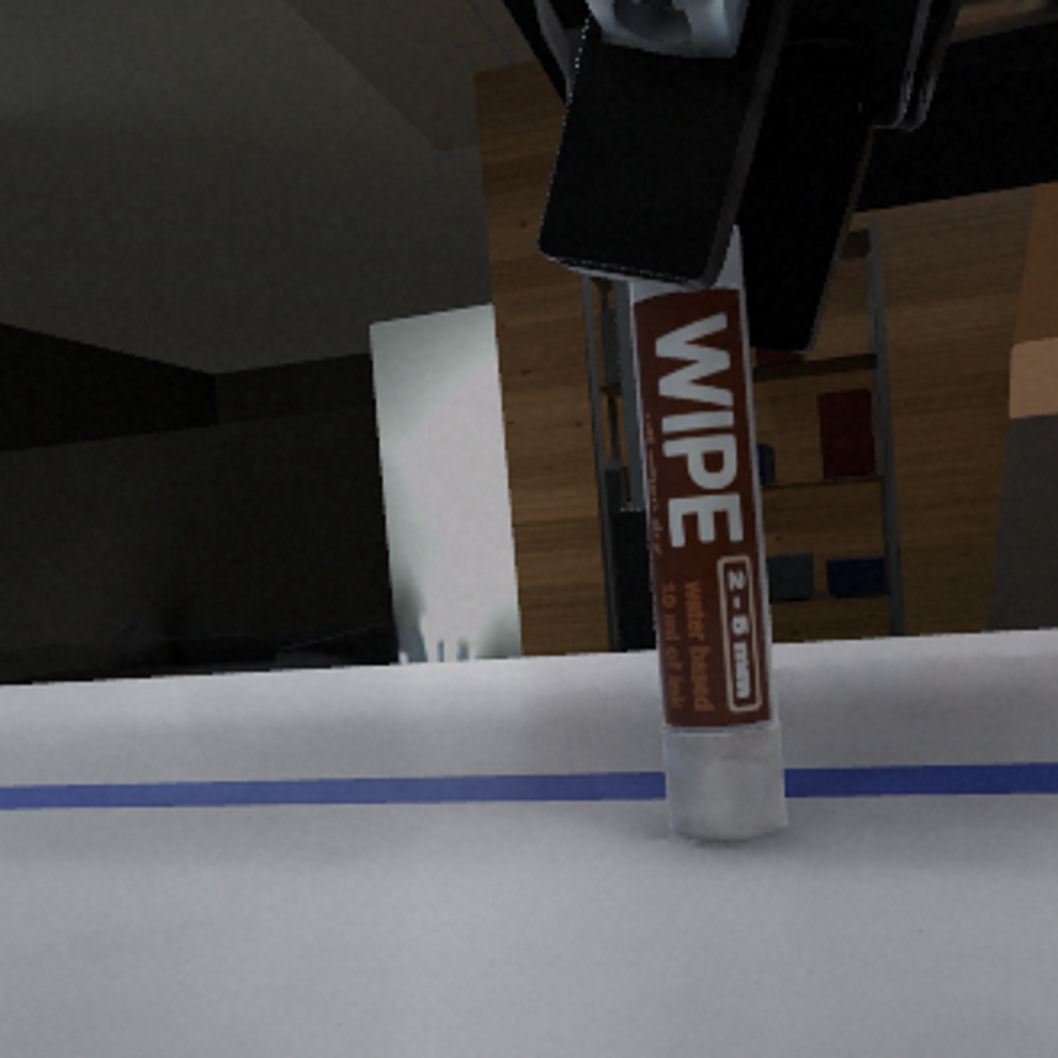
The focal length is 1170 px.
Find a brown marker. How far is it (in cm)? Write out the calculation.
Pixel: (718, 590)
Endpoints: (649, 539), (761, 531)
Apparent size = sqrt((761 - 649)^2 + (539 - 531)^2) = 112 px
Actual size: about 1.6 cm
Depth = focal length * actual size / apparent size = 1170 * 1.6 / 112 = 16.7 cm
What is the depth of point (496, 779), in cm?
23.6
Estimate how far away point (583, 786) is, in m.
0.223
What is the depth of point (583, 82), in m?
0.139
